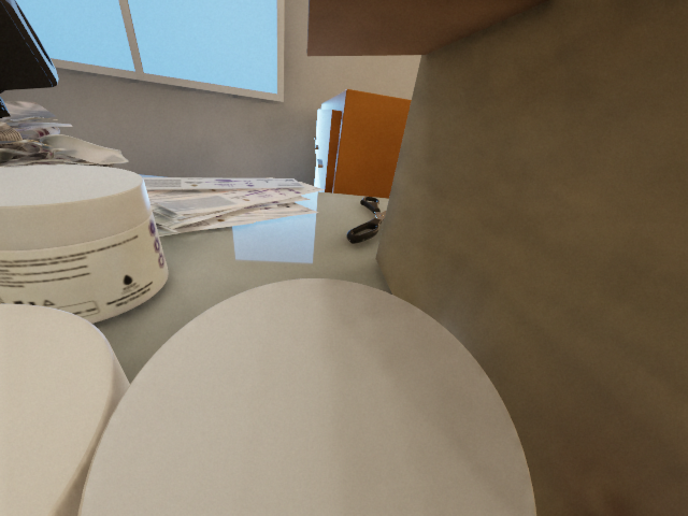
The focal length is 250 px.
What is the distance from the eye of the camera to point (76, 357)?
2.58 inches

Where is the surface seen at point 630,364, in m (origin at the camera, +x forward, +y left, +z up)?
(0.072, -0.083, -0.031)

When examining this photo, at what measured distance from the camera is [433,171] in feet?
0.603

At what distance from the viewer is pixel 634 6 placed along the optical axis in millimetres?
75

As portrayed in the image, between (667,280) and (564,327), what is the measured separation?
1.24 inches

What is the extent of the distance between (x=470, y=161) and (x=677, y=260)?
0.099 metres

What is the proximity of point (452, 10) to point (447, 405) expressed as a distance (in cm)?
15.6

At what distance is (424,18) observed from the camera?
0.119 m

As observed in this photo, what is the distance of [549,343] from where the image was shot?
0.311ft

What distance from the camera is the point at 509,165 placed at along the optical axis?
0.117 meters

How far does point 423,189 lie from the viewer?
0.199 m

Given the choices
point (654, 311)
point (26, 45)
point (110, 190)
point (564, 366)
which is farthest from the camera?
point (26, 45)

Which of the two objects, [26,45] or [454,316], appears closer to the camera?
[454,316]

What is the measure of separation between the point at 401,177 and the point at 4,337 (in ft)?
0.823

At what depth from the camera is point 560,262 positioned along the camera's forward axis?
9.2cm

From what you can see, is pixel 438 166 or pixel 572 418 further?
pixel 438 166

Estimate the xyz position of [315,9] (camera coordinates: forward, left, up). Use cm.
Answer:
(10.3, 1.2, 10.4)

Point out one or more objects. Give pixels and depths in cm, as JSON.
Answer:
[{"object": "black handled scissors", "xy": [353, 232], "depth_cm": 35.4}]
